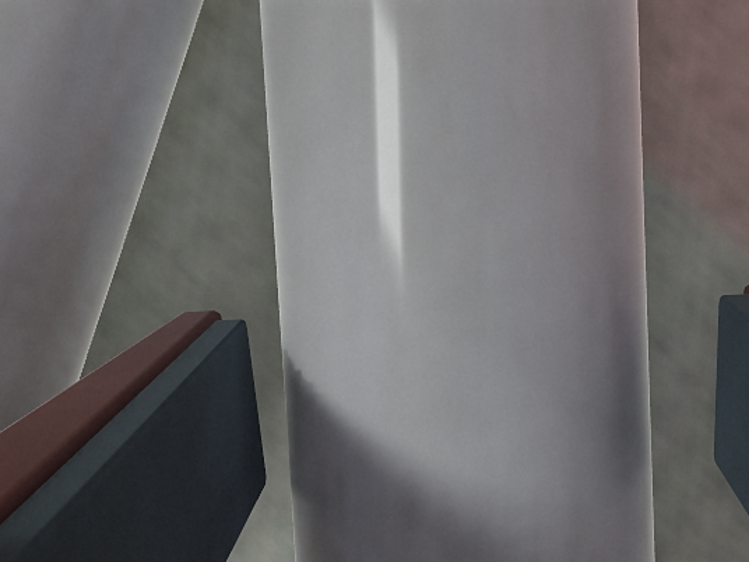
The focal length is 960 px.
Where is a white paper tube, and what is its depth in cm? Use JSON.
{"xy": [380, 136], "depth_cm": 8.7}
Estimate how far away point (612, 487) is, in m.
0.094
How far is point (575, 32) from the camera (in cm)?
8.9
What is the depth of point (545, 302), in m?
0.089
